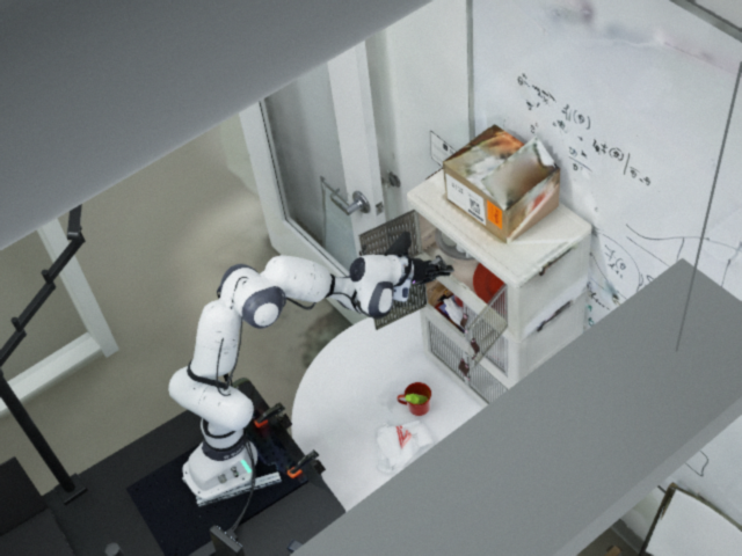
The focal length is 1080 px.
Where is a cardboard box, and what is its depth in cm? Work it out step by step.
Position in the image: (500, 170)
Opposite edges: (470, 140), (534, 224)
Apparent size = √((534 − 470)² + (224 − 140)²) = 106 px
Real size ≈ 30.1 cm
Depth = focal length × real size ÷ apparent size = 1080 × 30.1 ÷ 106 = 306.7 cm
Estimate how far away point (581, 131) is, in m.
2.850
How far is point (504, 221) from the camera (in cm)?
296.0
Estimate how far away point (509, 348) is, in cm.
321.5
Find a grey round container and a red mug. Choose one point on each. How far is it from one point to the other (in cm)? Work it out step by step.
Grey round container: at (450, 249), depth ≈ 339.1 cm
Red mug: at (416, 409), depth ≈ 362.3 cm
Offset in the image plane ≈ 53.8 cm
Depth offset = 362.3 − 339.1 = 23.2 cm
Total distance = √(offset in the image plane² + depth offset²) = √(53.8² + 23.2²) = 58.6 cm
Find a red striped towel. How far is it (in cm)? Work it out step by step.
Position in the image: (406, 437)
Opposite edges: (379, 455), (421, 422)
Apparent size = √((421 − 379)² + (455 − 422)²) = 53 px
Real size ≈ 18.3 cm
Depth = focal length × real size ÷ apparent size = 1080 × 18.3 ÷ 53 = 372.9 cm
